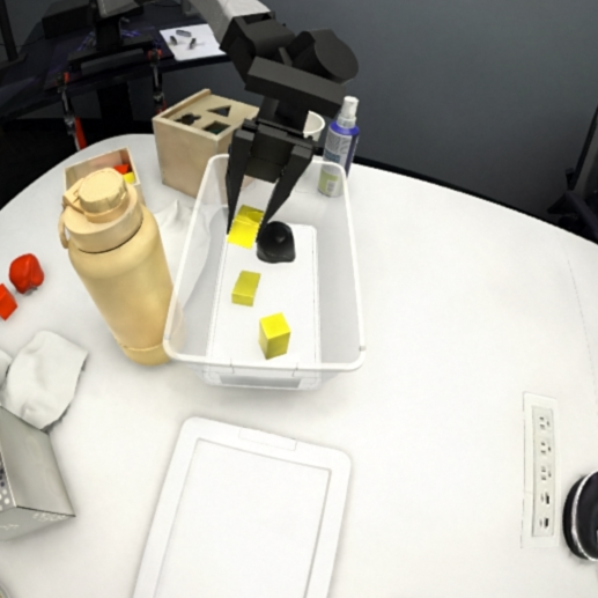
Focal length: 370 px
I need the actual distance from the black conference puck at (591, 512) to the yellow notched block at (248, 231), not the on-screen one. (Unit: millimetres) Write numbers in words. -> Six hundred four millimetres.
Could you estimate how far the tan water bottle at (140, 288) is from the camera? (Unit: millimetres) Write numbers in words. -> Three hundred twenty-three millimetres.
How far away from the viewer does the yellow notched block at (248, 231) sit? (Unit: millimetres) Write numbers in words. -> Four hundred eleven millimetres.
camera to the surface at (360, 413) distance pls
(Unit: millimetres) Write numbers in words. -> Four hundred forty-two millimetres.
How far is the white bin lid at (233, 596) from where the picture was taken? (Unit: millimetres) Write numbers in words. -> Two hundred ninety-eight millimetres.
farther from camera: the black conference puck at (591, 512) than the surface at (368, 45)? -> Nope.
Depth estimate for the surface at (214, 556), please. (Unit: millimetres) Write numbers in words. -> Three hundred twenty-one millimetres.
